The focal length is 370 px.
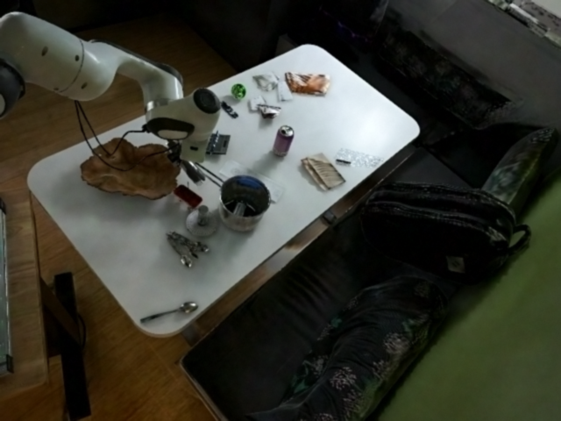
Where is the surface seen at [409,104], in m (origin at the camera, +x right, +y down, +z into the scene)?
(0.789, -0.644, 2.253)

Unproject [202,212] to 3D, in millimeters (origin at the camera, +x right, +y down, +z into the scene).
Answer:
(-249, 7, 1171)

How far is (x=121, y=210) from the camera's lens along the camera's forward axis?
1213mm

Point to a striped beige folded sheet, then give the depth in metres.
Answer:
(332,180), 1.471 metres

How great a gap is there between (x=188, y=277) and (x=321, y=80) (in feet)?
3.877

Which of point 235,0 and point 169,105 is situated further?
point 235,0

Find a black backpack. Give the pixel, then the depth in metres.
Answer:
(441,225), 1.328 metres

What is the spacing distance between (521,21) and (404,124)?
814mm

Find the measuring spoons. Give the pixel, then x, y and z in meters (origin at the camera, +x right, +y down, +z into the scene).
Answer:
(185, 259), at (-0.300, 0.154, 1.167)

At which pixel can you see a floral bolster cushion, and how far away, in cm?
[345,363], 114.2 cm

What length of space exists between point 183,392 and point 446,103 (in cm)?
211.0

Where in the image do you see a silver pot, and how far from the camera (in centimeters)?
(233, 190), 131.3 centimeters

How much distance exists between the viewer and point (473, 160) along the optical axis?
6.919ft

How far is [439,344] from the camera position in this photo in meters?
1.201

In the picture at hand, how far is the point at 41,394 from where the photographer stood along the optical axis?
150.2 centimetres

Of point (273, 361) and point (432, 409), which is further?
point (273, 361)

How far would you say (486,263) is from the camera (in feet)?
4.257

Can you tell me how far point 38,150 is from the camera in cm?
210.9

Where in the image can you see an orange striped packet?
(318, 83)

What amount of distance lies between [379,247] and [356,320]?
0.356 metres

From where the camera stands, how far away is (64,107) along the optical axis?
231.6 cm

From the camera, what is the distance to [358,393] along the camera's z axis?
105.7cm

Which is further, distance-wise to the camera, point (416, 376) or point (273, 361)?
point (273, 361)
